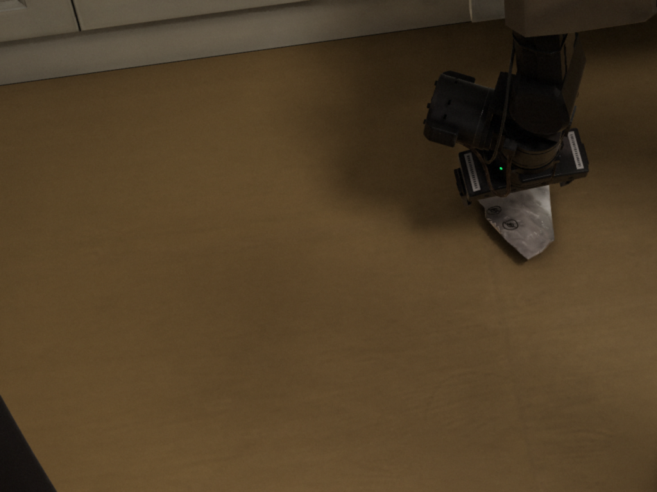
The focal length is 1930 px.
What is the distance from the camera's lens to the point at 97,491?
1874mm

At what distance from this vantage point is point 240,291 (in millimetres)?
1997

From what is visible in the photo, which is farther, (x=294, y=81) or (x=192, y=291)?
(x=294, y=81)

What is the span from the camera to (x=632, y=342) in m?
1.920

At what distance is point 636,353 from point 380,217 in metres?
0.311

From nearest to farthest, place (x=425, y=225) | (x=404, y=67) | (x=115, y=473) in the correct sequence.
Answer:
(x=115, y=473) < (x=425, y=225) < (x=404, y=67)

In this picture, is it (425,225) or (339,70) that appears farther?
(339,70)

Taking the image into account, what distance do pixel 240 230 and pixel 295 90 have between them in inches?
7.78

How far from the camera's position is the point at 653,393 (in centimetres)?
188.4

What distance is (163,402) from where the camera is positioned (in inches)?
75.86

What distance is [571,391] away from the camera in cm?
189.3

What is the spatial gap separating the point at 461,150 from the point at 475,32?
6.70 inches

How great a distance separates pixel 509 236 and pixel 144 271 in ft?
1.251

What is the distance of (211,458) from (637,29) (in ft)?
2.286

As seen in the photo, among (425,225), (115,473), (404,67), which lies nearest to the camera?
(115,473)

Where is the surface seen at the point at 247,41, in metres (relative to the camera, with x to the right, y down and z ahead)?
(-0.091, -0.230, 2.175)

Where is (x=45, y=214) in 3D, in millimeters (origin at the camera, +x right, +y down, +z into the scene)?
(-304, -34, 2079)

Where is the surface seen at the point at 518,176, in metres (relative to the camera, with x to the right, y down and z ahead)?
(0.180, -0.066, 1.831)

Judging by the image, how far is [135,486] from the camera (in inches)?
73.78

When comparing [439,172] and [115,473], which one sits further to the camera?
[439,172]

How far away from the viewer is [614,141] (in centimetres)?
206.8

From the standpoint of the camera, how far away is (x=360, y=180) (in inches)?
81.41

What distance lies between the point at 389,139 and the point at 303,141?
0.094 metres
